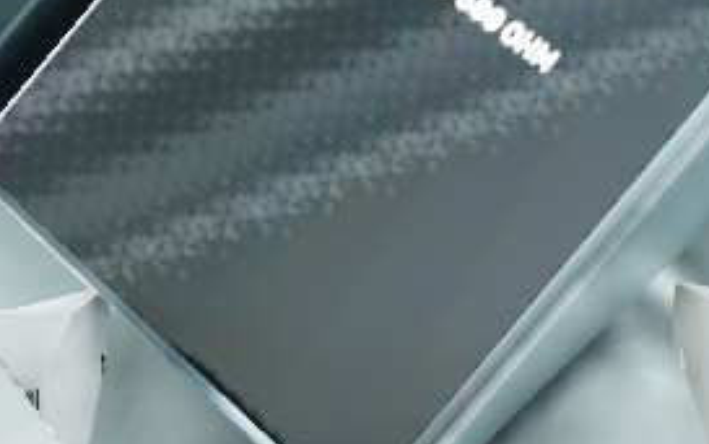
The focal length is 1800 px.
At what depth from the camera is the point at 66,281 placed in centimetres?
24.6

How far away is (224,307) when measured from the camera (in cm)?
21.3

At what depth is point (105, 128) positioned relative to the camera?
223mm

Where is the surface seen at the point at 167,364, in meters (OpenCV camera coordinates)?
(-0.025, 0.019, 0.240)

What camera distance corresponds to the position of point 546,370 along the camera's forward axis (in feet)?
0.766

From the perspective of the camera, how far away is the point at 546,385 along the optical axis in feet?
0.783

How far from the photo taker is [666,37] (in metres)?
0.205

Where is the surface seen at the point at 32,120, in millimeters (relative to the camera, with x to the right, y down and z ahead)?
(-40, -13, 226)

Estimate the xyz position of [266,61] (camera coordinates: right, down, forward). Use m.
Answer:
(-0.011, -0.020, 0.219)

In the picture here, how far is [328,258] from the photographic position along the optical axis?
0.692 feet

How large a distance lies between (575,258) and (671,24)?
29mm

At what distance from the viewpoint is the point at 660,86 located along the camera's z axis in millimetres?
204

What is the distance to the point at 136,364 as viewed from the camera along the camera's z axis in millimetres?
240
